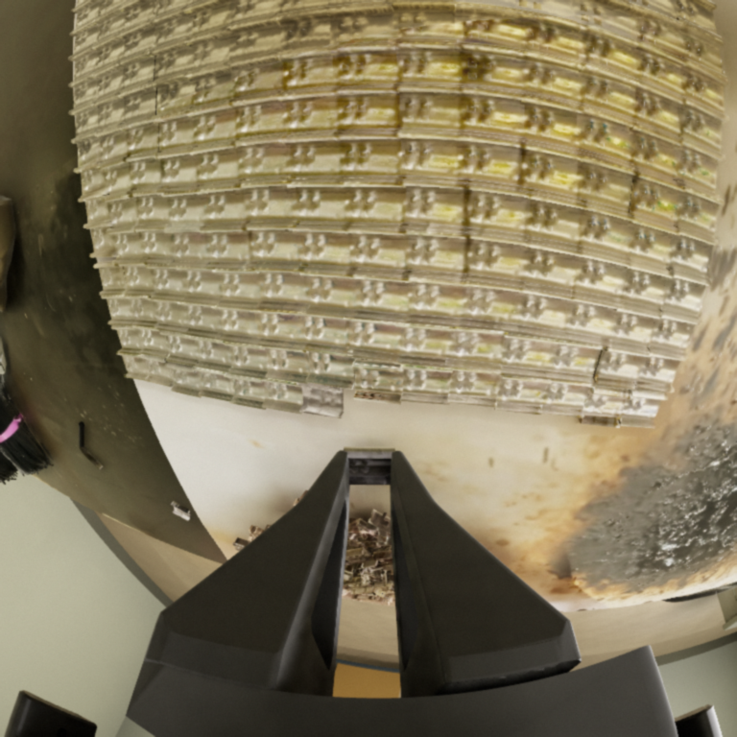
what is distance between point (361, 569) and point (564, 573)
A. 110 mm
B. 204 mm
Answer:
A
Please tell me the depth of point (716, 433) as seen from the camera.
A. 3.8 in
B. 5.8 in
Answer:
A
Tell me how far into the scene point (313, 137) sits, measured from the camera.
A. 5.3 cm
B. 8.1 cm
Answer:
B
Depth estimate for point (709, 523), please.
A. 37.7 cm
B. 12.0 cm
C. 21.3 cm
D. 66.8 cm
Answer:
B
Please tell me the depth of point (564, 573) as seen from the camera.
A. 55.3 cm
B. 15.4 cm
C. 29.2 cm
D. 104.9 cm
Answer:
B
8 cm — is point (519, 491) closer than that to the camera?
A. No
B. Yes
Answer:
A
